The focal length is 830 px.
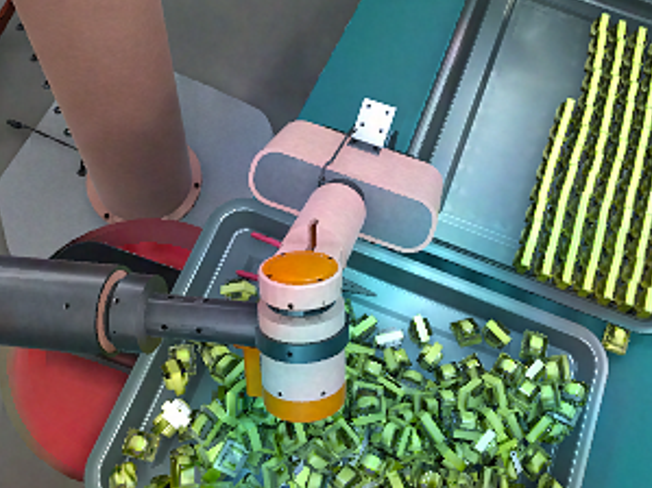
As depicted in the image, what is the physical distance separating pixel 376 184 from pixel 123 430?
298 millimetres

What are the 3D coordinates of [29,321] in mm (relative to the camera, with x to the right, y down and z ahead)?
(-186, 48, 532)

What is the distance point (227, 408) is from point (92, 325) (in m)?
0.182

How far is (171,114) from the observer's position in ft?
4.162

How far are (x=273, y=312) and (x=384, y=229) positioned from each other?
153 millimetres

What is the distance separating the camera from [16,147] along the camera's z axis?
1599 mm

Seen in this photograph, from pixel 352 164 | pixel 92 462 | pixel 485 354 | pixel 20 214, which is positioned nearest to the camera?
pixel 352 164

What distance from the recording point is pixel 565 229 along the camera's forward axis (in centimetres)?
79.9

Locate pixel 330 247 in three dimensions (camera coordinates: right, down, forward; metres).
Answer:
(0.003, 0.002, 0.531)

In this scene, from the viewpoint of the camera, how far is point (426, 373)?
29.57 inches

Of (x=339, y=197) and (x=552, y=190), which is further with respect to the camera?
(x=552, y=190)

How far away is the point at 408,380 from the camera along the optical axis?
2.300 feet

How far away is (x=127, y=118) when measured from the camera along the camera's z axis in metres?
1.182

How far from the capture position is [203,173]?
5.190ft

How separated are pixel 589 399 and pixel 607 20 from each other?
0.417m

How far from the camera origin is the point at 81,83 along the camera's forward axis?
108.6 cm

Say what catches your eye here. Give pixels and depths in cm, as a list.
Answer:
- component rows [642,303]: 76.9 cm
